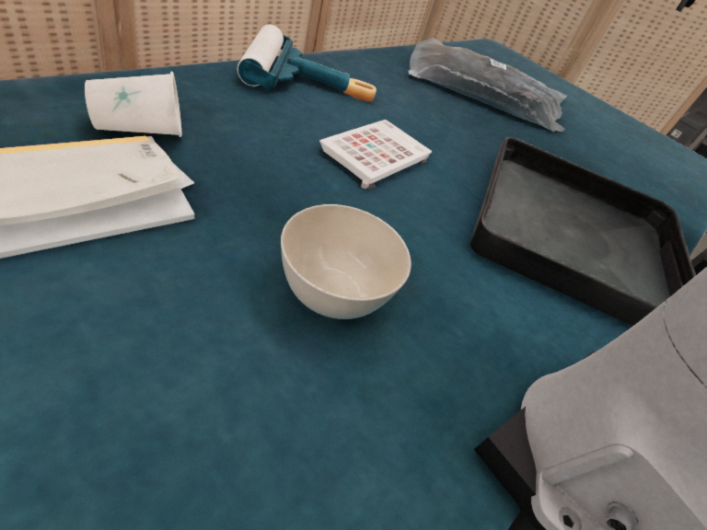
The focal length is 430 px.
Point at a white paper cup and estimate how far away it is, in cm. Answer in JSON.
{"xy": [138, 114], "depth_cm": 48.3}
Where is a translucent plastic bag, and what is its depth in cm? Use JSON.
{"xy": [490, 90], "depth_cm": 84.1}
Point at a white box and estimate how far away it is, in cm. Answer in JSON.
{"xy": [368, 148], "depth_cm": 60.0}
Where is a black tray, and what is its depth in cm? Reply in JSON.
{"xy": [538, 190], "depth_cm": 67.0}
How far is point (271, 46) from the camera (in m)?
0.700
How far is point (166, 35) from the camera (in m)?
0.876
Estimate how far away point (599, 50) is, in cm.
114.3
